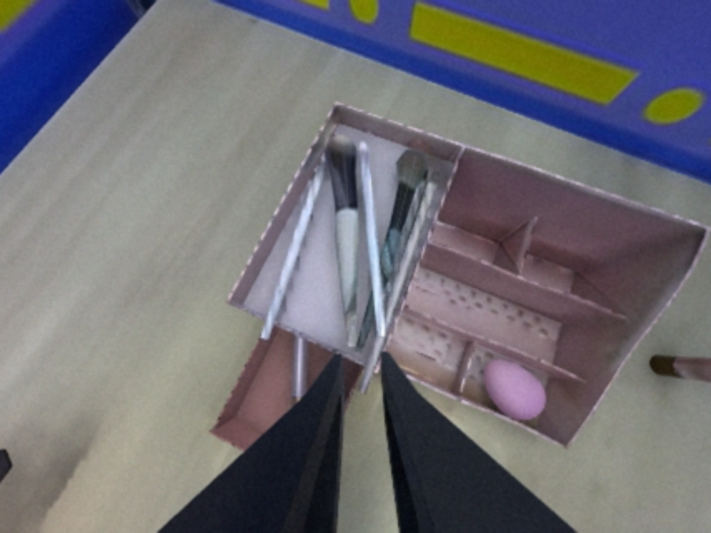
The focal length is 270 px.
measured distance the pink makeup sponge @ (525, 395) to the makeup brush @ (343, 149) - 23 cm
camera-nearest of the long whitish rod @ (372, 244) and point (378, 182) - the long whitish rod @ (372, 244)
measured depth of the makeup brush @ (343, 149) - 19 cm
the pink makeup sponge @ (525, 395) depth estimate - 21 cm
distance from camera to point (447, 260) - 24 cm
